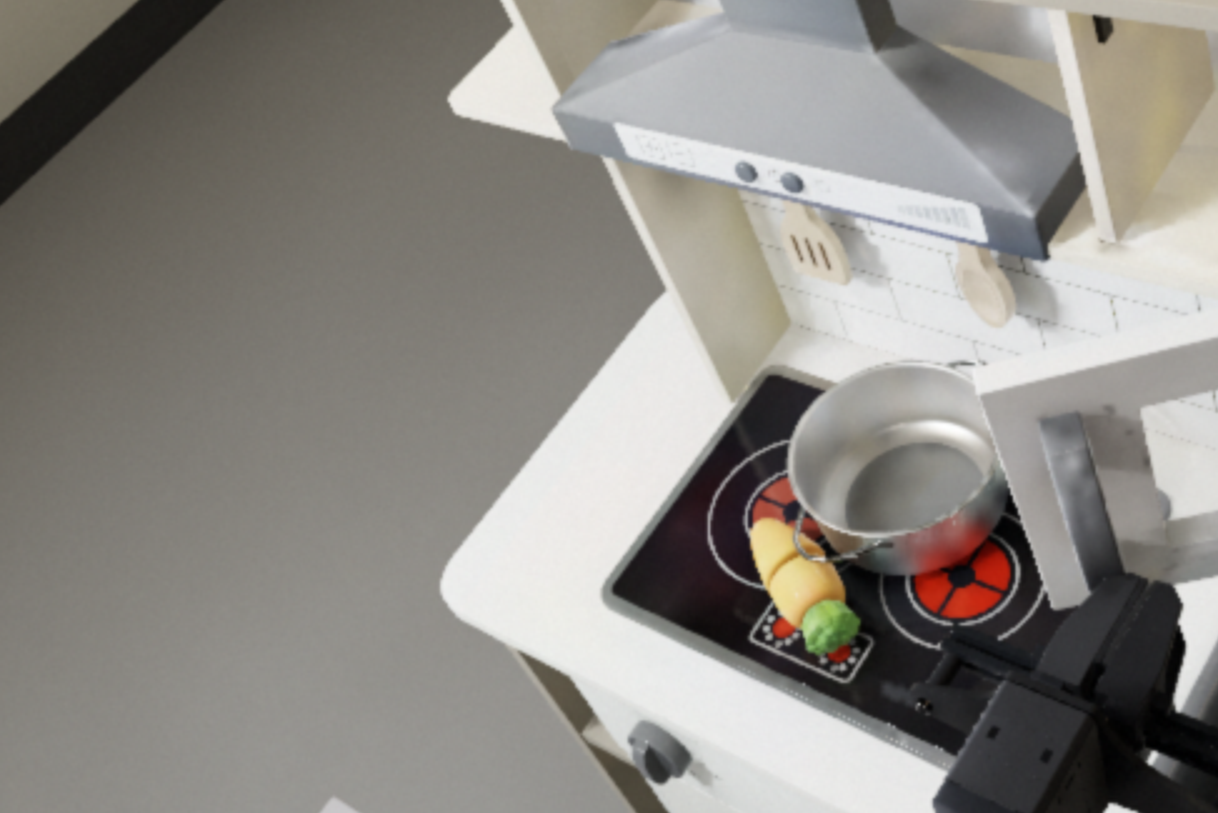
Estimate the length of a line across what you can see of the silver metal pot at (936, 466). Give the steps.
Actual size ≈ 12.3 cm
Edge pixels: (889, 363), (906, 575)
Size in pixels = √((906 - 889)² + (575 - 363)²) = 213 px
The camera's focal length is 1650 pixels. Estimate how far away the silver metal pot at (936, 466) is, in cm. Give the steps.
Depth = focal length · actual size / size in pixels = 1650 · 12.3 / 213 = 95.3 cm
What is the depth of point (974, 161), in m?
0.684
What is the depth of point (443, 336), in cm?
204.8
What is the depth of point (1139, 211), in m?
0.676
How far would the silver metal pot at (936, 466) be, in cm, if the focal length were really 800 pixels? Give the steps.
Depth = focal length · actual size / size in pixels = 800 · 12.3 / 213 = 46.2 cm
